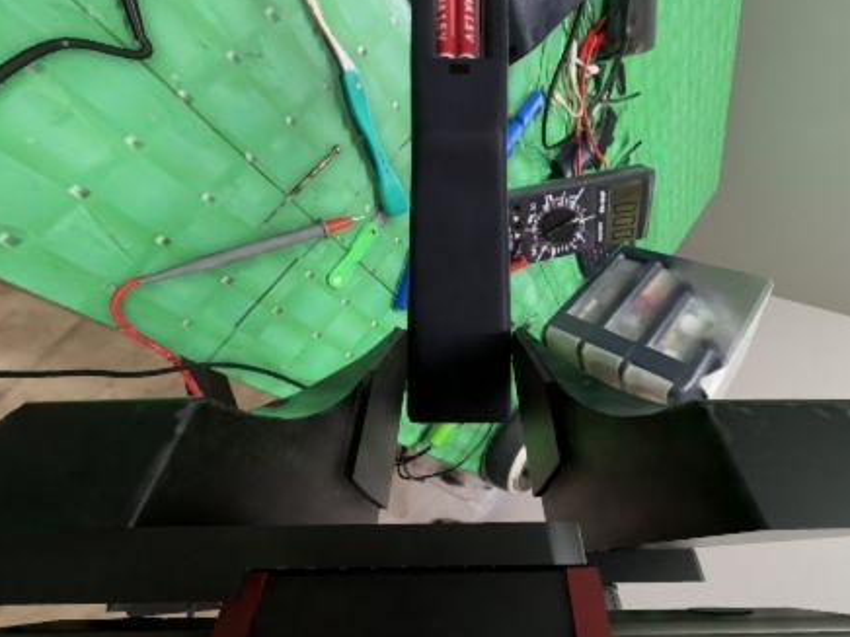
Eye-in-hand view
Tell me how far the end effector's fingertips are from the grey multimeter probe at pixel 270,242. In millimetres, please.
Distance is 176 mm.
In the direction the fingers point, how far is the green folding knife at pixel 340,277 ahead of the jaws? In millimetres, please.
About 119 mm.
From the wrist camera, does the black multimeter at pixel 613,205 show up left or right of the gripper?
Pretty sure it's right.
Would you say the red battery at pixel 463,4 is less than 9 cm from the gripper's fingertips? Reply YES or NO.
NO
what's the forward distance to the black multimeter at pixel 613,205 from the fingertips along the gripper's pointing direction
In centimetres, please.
22.4 cm from the fingertips.
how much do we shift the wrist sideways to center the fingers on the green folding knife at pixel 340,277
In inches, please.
It comes to 4.1 in to the left.
